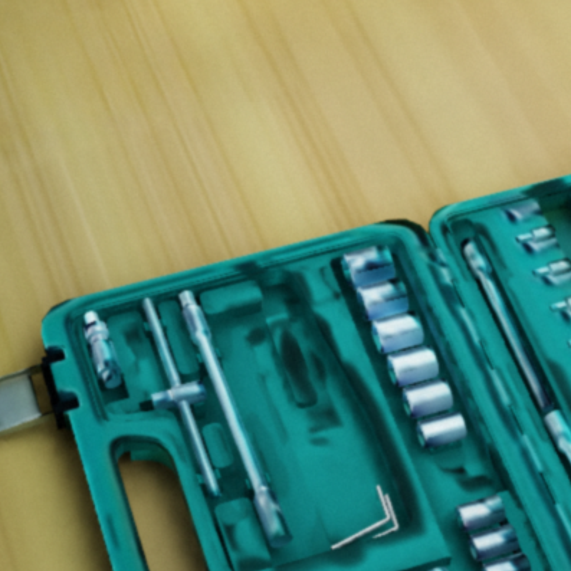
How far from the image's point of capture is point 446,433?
0.770 meters

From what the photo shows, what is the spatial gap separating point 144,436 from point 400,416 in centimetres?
12.2

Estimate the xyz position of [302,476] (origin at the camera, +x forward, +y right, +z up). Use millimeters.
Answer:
(774, 8, -89)

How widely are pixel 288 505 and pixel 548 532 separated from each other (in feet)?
0.392

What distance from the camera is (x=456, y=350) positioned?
79.6 centimetres

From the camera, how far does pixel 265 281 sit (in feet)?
2.735

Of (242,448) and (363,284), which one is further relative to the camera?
(363,284)

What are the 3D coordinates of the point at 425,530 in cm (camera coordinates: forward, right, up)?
(74.4, 6.3, -11.0)

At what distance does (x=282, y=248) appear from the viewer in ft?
2.728

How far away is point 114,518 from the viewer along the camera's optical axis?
743 mm

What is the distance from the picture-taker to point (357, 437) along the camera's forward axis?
0.786 metres

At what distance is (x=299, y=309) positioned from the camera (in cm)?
82.9

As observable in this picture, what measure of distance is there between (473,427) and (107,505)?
17.6 centimetres

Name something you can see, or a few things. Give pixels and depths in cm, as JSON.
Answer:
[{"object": "extension bar", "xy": [263, 502], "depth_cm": 74.4}]

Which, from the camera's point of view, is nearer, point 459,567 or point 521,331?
point 459,567

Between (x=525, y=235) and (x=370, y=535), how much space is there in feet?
0.600

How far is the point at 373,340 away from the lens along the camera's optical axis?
0.814 m
